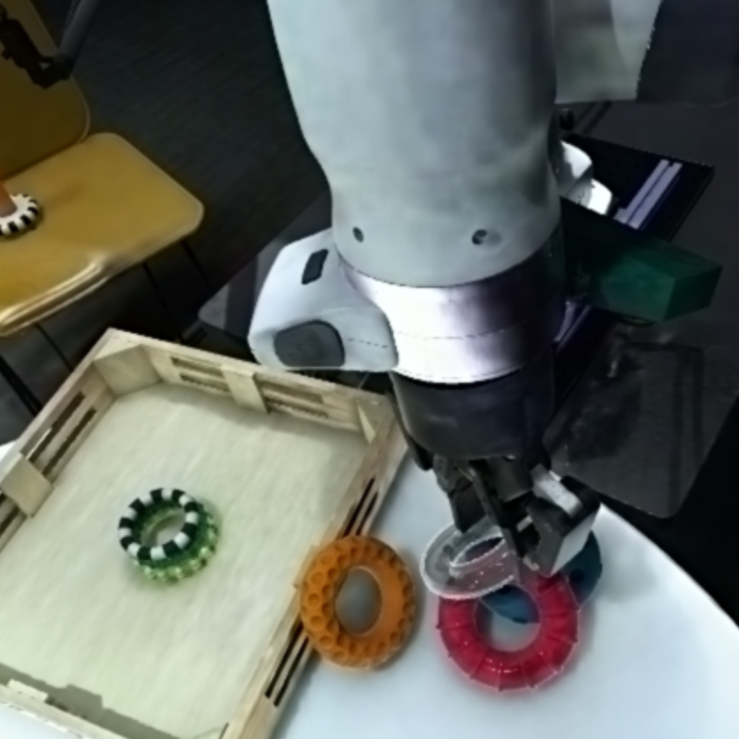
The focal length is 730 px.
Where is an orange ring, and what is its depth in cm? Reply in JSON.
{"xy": [390, 639], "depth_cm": 49.1}
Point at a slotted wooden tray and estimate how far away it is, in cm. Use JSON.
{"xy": [274, 450], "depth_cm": 61.3}
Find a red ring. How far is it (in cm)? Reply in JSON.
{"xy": [471, 643], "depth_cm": 47.7}
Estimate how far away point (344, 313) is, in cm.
27.9
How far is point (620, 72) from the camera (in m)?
0.27
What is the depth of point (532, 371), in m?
0.31
